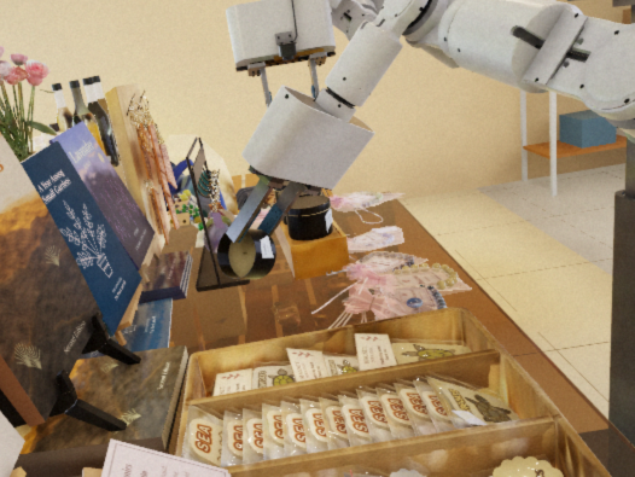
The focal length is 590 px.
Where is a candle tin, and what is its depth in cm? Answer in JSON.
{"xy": [260, 256], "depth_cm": 70.6}
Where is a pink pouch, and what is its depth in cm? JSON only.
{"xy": [386, 234], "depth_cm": 87.6}
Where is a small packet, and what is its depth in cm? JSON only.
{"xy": [374, 408], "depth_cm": 45.5}
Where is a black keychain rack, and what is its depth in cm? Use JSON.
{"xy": [211, 279], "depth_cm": 86.3}
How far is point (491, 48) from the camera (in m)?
0.485
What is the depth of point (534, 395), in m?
0.432
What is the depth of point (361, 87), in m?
0.630
